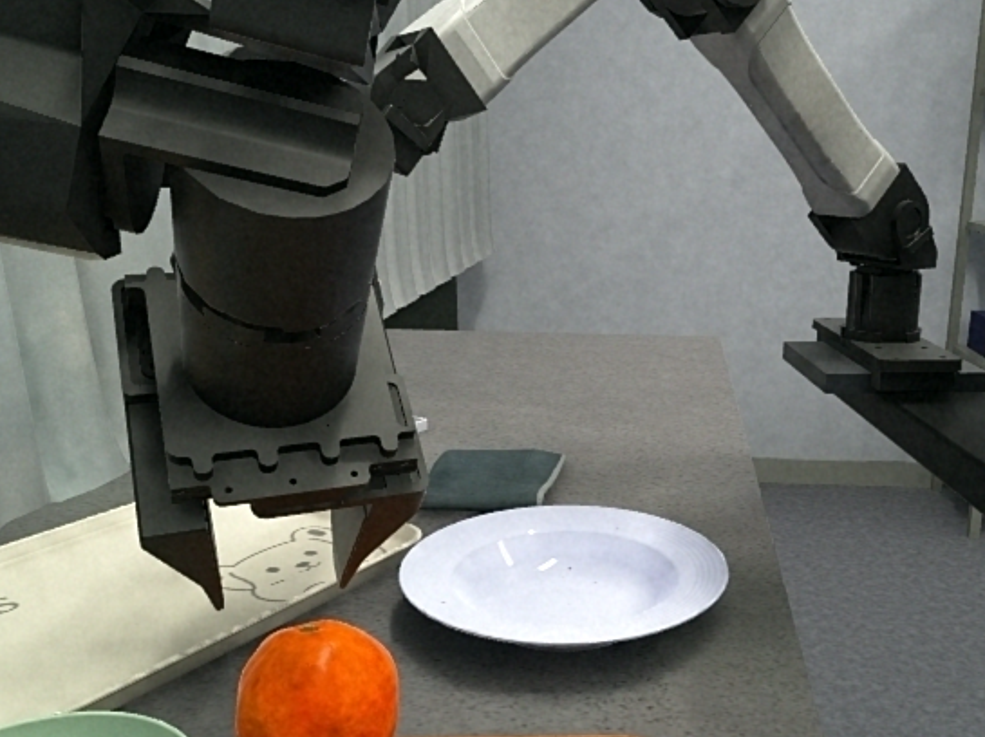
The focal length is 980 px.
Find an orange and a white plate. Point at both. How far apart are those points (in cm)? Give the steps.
Orange: at (286, 730), depth ≈ 42.5 cm
White plate: at (633, 560), depth ≈ 72.5 cm
Difference across the image ≈ 16.3 cm
Depth difference = 72.5 − 42.5 = 30.0 cm
Distance = √(difference across the image² + depth difference²) = √(16.3² + 30.0²) = 34.1 cm
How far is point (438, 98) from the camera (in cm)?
57.2
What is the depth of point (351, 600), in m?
0.699
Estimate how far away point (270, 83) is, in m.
0.257
